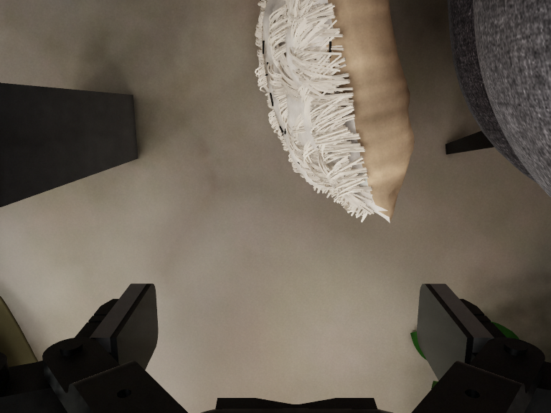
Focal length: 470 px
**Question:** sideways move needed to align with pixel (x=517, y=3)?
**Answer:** Best guess: 8.4 inches to the right.

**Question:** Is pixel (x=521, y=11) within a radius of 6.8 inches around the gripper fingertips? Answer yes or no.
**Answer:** no

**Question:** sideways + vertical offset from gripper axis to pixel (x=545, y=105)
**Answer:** Approximately 9.0 inches to the right and 2.4 inches up.

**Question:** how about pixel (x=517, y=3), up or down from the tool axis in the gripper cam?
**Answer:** Head up to aim at pixel (x=517, y=3).

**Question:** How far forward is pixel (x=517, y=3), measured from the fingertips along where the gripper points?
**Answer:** It's 12.0 inches.

